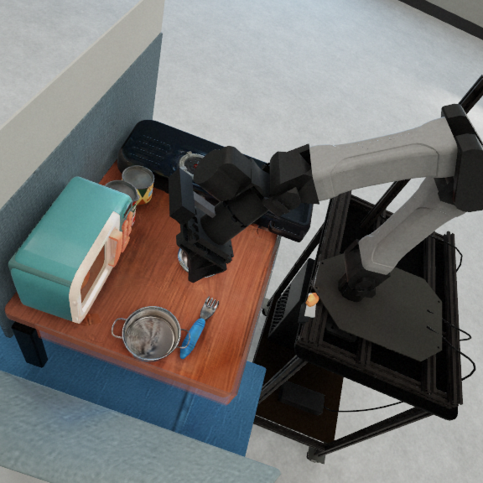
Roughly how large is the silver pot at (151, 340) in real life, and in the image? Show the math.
Actual span ~ 9.9 cm
Edges: (124, 346), (177, 320)
Span in the image = sqrt((177 - 124)**2 + (346 - 320)**2) = 59 px
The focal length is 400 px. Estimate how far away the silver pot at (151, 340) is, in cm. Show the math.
Depth = focal length * actual span / span in the image = 400 * 9.9 / 59 = 67.1 cm
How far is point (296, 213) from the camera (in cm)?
99.8
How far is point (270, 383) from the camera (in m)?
0.974
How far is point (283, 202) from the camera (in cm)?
56.1
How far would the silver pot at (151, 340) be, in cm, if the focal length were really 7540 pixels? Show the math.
Depth = focal length * actual span / span in the image = 7540 * 9.9 / 59 = 1265.2 cm
